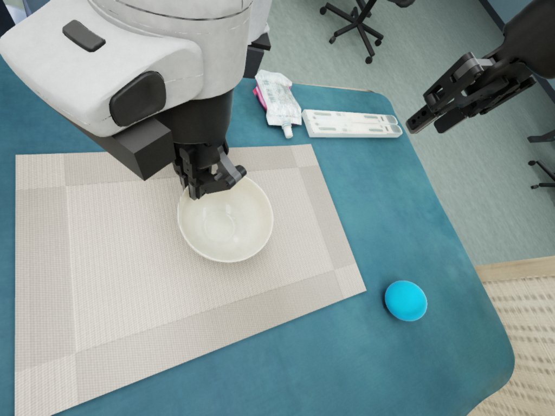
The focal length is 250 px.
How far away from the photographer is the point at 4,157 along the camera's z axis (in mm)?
311

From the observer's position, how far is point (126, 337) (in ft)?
0.946

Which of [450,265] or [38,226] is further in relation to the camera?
[450,265]

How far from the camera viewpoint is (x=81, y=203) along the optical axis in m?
0.322

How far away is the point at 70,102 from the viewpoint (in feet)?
0.367

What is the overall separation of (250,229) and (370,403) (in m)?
0.312

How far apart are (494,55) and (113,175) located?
1.552 ft

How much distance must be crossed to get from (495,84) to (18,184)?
1.841 feet

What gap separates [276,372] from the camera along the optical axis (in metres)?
0.336

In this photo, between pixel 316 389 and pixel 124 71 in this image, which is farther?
pixel 316 389

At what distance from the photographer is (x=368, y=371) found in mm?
384

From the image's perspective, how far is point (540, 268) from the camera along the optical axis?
0.494 m

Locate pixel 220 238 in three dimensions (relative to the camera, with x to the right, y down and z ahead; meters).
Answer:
(-0.080, 0.042, 0.348)

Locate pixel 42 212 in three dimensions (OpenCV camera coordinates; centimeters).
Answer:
(-28.5, 0.5, 30.3)

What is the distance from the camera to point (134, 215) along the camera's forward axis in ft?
1.115

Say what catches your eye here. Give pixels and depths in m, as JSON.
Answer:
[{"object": "blue ball", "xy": [407, 298], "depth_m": 0.396}, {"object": "cream bowl", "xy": [239, 215], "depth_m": 0.366}, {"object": "white folded laptop stand", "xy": [346, 121], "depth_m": 0.567}]

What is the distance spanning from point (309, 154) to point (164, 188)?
277mm

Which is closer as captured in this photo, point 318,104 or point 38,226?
point 38,226
